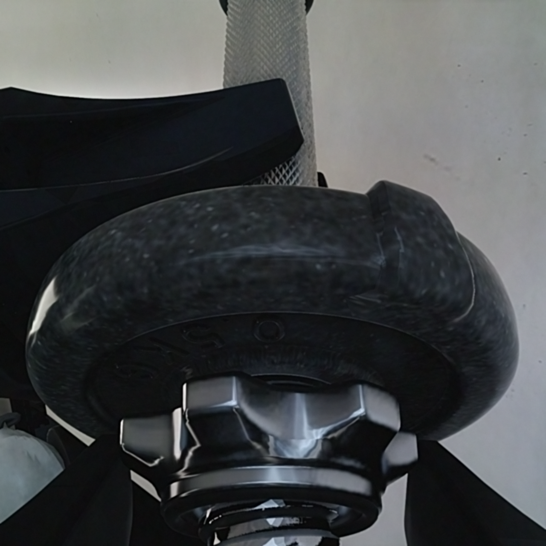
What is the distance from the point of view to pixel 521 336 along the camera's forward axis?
0.295m

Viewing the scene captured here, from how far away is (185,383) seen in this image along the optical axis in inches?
3.69

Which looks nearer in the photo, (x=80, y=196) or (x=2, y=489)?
(x=80, y=196)

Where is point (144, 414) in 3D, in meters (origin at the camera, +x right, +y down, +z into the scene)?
(-0.023, 0.025, 0.105)

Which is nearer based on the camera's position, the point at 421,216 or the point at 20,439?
the point at 421,216

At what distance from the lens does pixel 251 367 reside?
0.102m

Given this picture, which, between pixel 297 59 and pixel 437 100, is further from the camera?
pixel 437 100

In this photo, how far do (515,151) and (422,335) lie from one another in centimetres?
21.9

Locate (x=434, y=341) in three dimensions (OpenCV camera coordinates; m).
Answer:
(0.025, 0.011, 0.095)

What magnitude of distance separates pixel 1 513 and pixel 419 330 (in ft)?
3.599

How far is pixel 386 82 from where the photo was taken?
0.334 metres

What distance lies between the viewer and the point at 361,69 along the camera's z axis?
13.62 inches

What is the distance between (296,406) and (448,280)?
31 mm

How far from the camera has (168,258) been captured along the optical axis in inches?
3.26

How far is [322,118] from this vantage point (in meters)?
0.378

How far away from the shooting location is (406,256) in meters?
0.082

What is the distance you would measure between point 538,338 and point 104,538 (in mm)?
244
